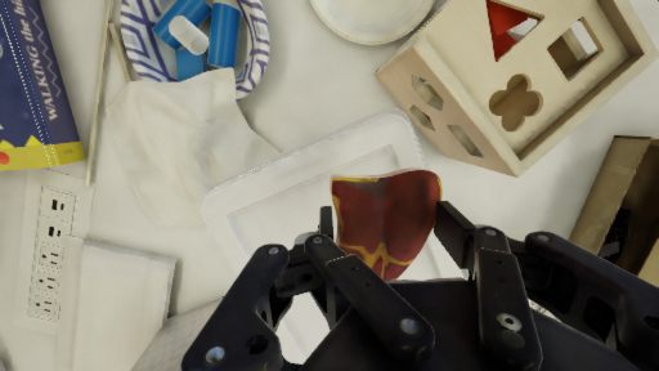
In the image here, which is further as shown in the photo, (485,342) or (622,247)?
(622,247)

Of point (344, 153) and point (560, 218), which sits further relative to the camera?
point (560, 218)

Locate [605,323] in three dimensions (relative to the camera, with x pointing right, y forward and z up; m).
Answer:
(0.095, 0.096, -0.048)

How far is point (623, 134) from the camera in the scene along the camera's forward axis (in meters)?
0.378

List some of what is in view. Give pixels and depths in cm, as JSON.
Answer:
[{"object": "wooden chopsticks", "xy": [107, 10], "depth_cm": 30.7}, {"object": "wooden shape sorter box", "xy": [470, 125], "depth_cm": 23.0}, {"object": "blue cylinder", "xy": [223, 44], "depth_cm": 29.7}, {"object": "white power strip", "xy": [55, 208], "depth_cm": 35.7}]

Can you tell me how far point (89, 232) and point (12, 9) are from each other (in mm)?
254

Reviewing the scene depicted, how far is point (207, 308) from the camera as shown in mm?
386

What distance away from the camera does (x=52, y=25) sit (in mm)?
312

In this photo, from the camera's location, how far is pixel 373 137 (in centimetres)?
23.6

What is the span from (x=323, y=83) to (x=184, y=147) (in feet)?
0.590

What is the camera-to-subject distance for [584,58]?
25.9 centimetres

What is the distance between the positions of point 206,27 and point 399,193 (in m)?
0.304

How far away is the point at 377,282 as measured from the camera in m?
0.085

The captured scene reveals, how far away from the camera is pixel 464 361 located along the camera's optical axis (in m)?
0.067

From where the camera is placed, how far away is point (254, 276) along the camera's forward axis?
99 mm

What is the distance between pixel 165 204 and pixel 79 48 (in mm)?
200

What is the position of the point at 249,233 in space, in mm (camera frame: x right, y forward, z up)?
(-74, 255, -44)

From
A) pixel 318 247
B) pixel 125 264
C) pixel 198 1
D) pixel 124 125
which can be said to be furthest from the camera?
pixel 125 264
